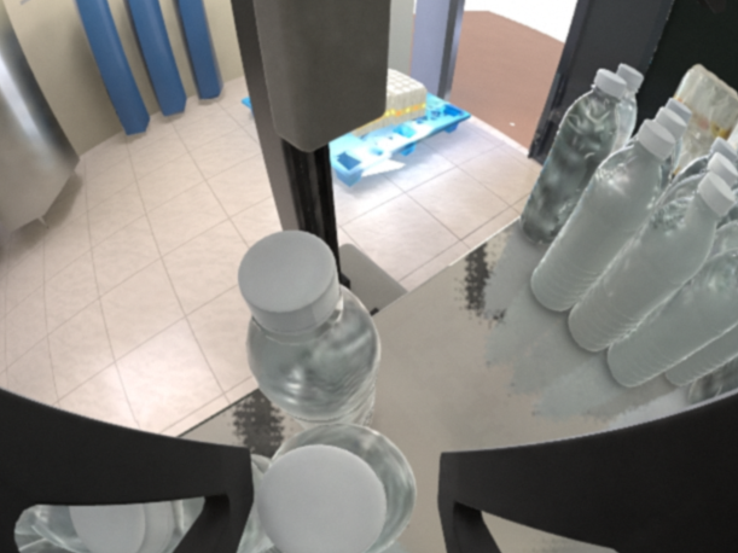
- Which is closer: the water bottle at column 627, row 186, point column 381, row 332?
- the water bottle at column 627, row 186
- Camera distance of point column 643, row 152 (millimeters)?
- 171 millimeters
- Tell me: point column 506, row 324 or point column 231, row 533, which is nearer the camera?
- point column 231, row 533
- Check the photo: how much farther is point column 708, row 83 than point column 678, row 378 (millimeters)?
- 329 millimeters
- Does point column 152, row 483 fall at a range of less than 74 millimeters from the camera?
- yes
